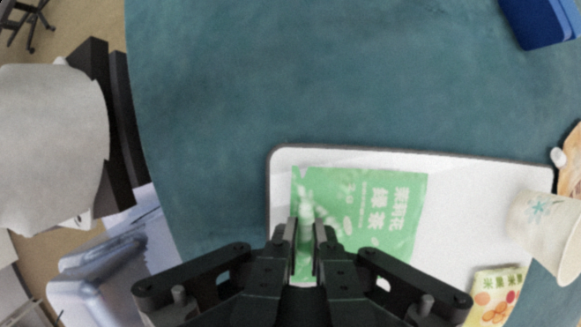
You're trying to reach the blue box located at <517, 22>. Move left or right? Right.
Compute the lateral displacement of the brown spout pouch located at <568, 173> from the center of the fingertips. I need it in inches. Right 12 in.
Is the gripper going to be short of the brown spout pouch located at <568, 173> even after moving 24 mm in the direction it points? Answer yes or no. No.
